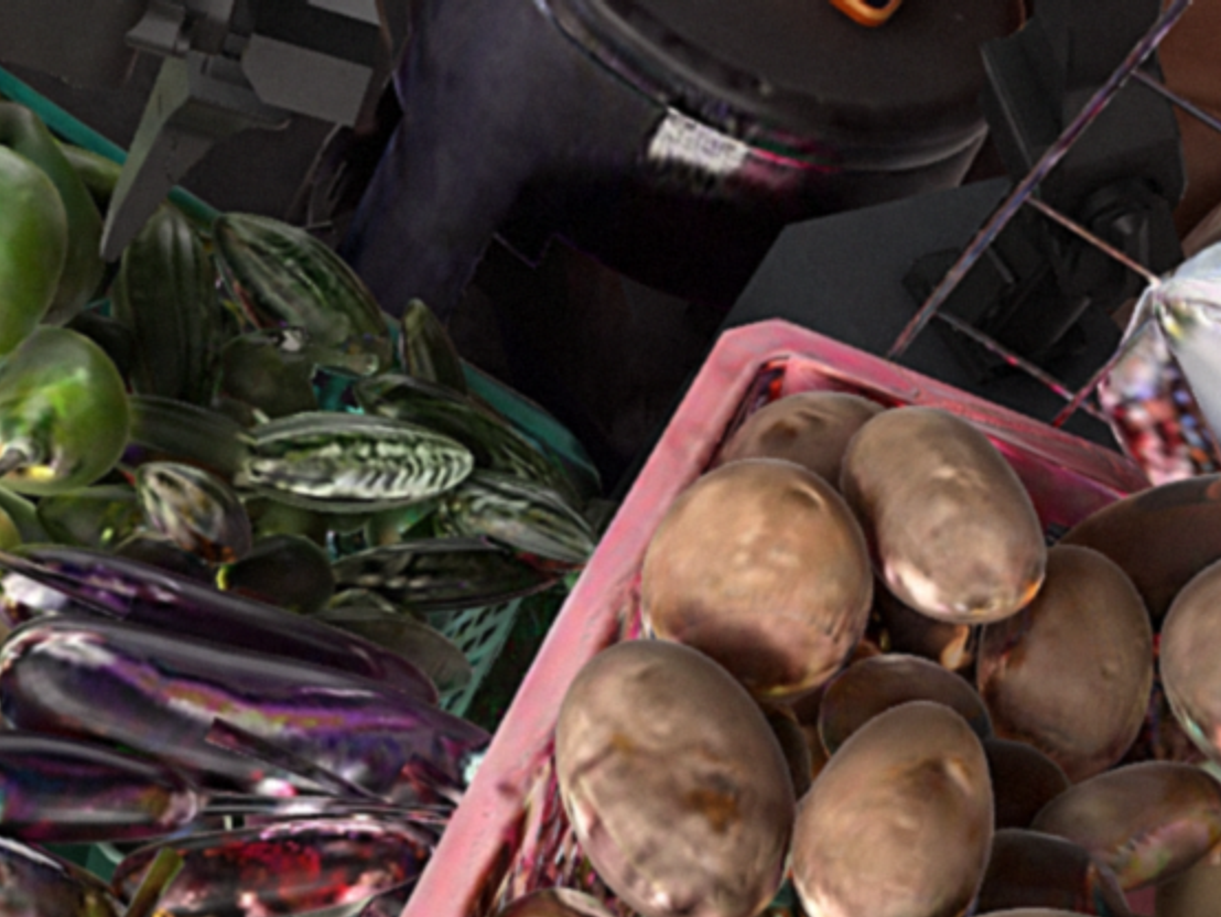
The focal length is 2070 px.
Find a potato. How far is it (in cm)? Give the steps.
Pixel: (884, 874)
Edges: (793, 825), (993, 825)
Apparent size = 993 - 793 = 200 px
Physical size: about 4.9 cm
Depth = focal length * physical size / apparent size = 2070 * 4.9 / 200 = 50.7 cm
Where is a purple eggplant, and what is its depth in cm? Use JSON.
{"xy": [49, 772], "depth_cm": 54.2}
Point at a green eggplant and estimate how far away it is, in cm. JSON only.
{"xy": [3, 426], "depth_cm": 57.9}
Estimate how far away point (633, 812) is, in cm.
49.8
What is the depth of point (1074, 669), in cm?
56.6
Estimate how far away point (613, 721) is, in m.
0.50
